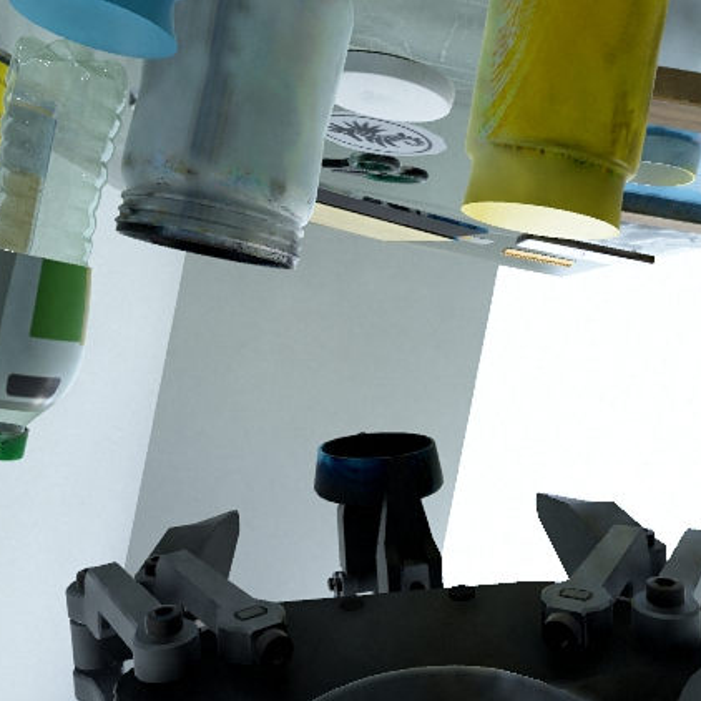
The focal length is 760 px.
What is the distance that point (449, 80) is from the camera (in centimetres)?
43.9

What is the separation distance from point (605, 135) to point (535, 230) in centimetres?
5.1

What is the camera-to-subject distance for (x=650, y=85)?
240 mm

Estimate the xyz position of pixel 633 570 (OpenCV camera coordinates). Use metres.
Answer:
(0.053, 0.041, 0.141)

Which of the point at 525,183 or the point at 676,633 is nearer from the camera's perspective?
the point at 676,633

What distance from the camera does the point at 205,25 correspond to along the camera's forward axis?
311 mm

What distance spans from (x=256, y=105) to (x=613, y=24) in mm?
149

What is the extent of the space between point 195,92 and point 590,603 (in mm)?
265

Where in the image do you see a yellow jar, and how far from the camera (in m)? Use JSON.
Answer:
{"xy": [570, 158], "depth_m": 0.231}

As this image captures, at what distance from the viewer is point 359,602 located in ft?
0.454

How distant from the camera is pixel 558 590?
0.403 feet

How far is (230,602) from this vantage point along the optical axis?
126 mm

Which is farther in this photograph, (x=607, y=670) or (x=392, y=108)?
(x=392, y=108)

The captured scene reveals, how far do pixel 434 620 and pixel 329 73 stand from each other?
271 mm

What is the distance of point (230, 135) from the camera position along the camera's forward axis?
313 millimetres

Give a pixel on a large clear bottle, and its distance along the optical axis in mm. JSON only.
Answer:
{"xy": [80, 127], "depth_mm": 507}

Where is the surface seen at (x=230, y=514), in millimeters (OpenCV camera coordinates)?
(-34, 46, 213)

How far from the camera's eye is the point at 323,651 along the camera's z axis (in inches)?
4.79

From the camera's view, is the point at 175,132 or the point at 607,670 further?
the point at 175,132
